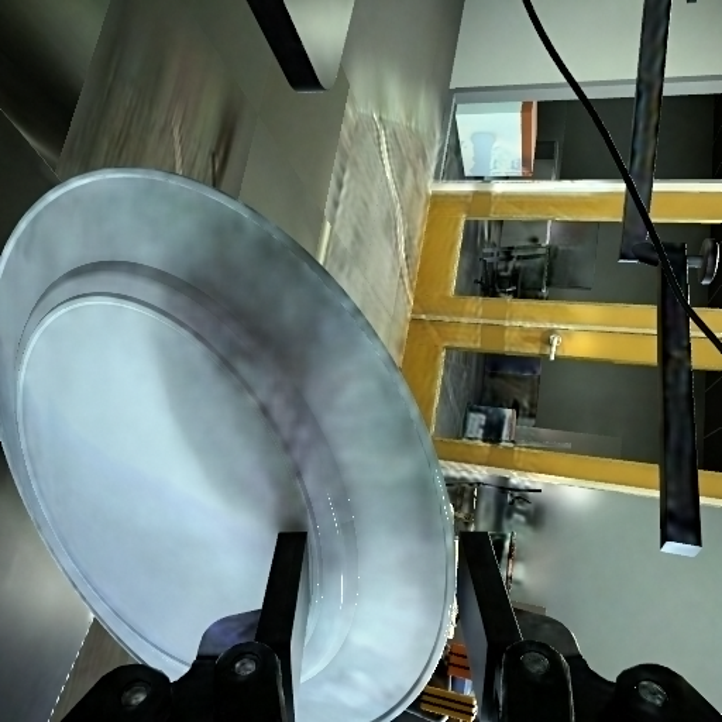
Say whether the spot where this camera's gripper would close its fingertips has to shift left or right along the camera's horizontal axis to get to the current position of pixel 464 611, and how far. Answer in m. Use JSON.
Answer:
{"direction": "right", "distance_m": 0.019}

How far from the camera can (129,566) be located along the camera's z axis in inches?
7.85

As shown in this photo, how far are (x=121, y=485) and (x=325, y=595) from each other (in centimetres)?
7.5

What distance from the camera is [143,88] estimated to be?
1334 mm

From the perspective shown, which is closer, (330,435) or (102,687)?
(102,687)

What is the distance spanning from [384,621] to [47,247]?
14.5cm

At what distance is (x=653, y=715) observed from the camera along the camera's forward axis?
0.10 m

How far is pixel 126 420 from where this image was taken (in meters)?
0.17

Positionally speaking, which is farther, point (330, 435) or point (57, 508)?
point (57, 508)

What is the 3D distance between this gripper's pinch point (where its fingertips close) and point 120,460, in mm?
86

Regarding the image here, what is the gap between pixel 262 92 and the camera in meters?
1.84

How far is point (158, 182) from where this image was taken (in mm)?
154

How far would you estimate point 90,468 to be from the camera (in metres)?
0.19

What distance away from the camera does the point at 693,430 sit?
40.7 cm

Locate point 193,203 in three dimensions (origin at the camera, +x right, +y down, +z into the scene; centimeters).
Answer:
(-4.2, -3.9, 14.9)

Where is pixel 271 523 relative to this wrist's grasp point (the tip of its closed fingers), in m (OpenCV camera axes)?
(-0.029, -0.009, 0.000)

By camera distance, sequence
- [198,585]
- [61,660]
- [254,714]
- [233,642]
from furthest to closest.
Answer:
[61,660] → [198,585] → [233,642] → [254,714]

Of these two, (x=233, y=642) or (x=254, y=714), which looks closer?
(x=254, y=714)

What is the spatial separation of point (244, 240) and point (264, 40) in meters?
1.94

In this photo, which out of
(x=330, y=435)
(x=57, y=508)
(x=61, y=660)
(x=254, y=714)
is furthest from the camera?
(x=61, y=660)

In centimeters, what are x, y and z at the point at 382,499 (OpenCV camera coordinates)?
(0.5, 3.3, 14.4)

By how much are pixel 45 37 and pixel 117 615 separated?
120.0 cm

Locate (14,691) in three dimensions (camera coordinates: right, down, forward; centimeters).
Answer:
(-14.7, 14.0, 25.4)

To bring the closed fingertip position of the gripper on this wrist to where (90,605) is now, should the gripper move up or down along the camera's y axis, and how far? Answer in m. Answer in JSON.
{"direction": "down", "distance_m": 0.047}

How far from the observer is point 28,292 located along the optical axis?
19.1 cm

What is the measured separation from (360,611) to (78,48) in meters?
1.31

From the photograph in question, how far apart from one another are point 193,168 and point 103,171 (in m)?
1.49
